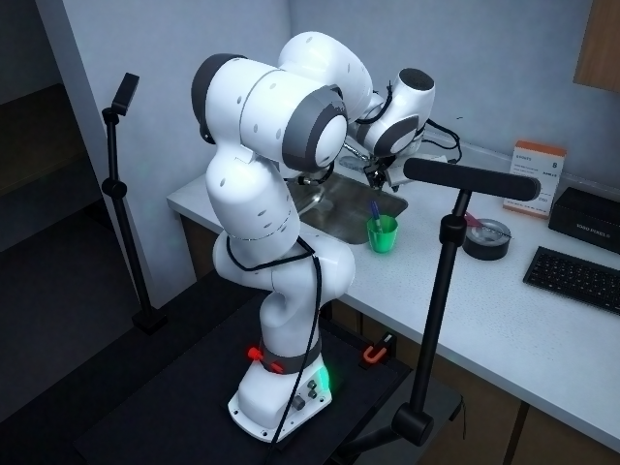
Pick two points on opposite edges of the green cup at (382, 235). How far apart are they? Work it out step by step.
Actual span ≈ 10.1 cm
Endpoints: (382, 215), (382, 253)
Span in pixels = 253 − 215 = 38 px
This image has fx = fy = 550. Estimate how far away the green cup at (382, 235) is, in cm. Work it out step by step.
Distance from the camera = focal length × actual span / span in pixels = 550 × 10.1 / 38 = 146.2 cm
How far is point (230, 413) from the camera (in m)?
1.115
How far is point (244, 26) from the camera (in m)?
1.713
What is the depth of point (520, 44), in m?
1.403
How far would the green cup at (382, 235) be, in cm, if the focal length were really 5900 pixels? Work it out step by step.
Distance from the camera = focal length × actual span / span in pixels = 5900 × 10.1 / 38 = 1568.2 cm
